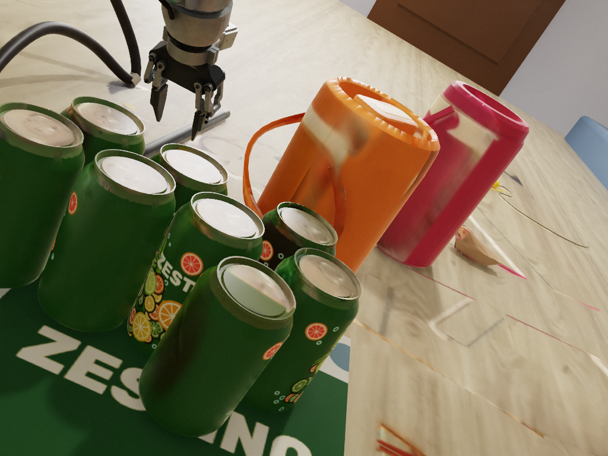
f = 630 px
How much further away from here is point (152, 79) than the green can near (89, 284)? Round it. Answer in a sentence.
Depth difference is 15in.
Which of the brown wedge near (468, 238) or point (98, 395) is the shorter distance from the camera? Tell me briefly.
Point (98, 395), I think.
Compute the depth of point (232, 305) in camera coordinates. Round it. Tell me briefly.
Maybe 14in.
What's the 3D distance the green can near (89, 284) to point (176, 150)? Round it. Answer in a sentence.
That's roughly 5in.
From the brown wedge near (468, 238), how far is point (109, 251)? Round it. Answer in a sentence.
It comes to 31in.
Estimate the distance from the camera to point (8, 44). Round it. Answer in a sentence.
Point (8, 44) sits about 27in away.
I want to know how far point (152, 79) is from point (8, 44). Round it. Tell me briefly.
Close to 7in.
